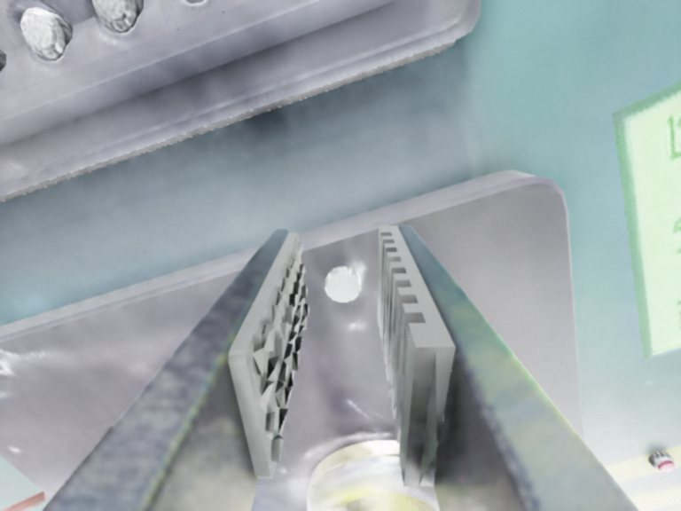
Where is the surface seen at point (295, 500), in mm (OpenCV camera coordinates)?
(-19, 104, 126)

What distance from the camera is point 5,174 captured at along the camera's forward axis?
0.091 m

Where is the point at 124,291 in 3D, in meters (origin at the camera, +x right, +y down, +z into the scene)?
(-0.071, 0.012, 0.098)

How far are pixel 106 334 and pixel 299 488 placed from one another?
95mm

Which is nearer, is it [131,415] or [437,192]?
[131,415]

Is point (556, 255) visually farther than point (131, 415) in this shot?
Yes

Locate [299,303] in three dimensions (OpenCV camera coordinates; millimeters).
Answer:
(-9, 10, 64)

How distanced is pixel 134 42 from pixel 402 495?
5.91 inches

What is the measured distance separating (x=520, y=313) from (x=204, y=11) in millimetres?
113

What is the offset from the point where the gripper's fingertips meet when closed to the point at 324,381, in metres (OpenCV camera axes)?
(-0.006, 0.038, 0.030)

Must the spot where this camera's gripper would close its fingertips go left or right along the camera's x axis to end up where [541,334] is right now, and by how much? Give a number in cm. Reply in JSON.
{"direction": "right", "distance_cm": 6.1}

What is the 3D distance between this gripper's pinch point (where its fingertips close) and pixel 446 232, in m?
0.031

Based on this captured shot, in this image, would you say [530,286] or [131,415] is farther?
[530,286]

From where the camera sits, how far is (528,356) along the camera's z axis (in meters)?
0.095

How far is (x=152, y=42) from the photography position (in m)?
0.069

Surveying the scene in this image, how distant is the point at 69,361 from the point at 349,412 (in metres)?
0.095

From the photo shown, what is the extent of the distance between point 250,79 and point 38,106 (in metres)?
0.053

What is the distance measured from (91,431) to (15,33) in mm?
126

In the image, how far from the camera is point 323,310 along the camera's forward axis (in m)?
0.089

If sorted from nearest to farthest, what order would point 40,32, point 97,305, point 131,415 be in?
1. point 131,415
2. point 40,32
3. point 97,305

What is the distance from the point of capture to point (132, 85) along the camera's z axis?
3.04 inches

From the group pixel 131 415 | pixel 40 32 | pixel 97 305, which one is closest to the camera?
pixel 131 415

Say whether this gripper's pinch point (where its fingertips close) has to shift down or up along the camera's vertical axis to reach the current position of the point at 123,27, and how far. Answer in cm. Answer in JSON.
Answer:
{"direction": "up", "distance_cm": 5.8}

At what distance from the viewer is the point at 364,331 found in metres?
0.092

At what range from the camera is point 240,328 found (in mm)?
36

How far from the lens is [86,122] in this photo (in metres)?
0.085

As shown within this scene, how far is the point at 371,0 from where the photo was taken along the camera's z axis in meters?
0.071
